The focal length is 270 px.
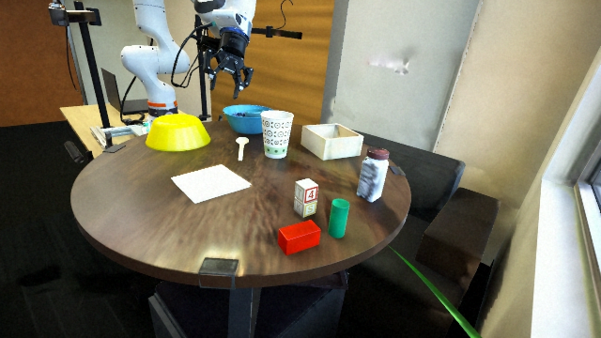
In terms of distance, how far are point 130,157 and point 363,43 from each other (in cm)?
197.4

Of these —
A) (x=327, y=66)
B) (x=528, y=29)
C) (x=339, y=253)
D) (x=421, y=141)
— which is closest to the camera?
(x=339, y=253)

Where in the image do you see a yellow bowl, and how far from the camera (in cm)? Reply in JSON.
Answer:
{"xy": [163, 136], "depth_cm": 71.2}

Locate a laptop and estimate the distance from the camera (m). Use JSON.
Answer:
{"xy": [112, 83], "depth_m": 1.615}

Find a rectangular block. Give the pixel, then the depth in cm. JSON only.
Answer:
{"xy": [309, 234], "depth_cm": 40.8}

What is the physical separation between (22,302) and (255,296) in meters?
1.452

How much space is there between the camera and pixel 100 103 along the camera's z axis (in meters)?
1.359

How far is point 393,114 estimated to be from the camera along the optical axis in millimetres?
2115

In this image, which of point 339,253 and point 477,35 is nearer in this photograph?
point 339,253

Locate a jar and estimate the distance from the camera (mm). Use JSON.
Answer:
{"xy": [369, 191], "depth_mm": 556}

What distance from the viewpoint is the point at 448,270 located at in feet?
3.985

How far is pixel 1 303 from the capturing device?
137.5 centimetres

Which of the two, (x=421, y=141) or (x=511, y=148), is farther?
(x=421, y=141)

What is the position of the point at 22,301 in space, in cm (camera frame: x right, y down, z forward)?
(-143.6, 68.5, 139.4)

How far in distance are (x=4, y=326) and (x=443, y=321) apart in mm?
1984

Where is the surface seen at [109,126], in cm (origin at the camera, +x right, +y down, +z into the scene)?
(-100.5, -22.5, 142.1)

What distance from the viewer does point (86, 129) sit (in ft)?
4.615

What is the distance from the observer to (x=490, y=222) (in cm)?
136.9

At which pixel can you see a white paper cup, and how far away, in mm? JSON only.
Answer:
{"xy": [281, 119], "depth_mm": 669}

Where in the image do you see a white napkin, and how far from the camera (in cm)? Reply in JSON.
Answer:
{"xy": [200, 191], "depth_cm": 53.9}

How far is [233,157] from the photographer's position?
0.713 metres

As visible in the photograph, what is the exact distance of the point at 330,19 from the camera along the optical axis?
2.267 m

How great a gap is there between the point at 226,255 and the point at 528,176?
78.32 inches
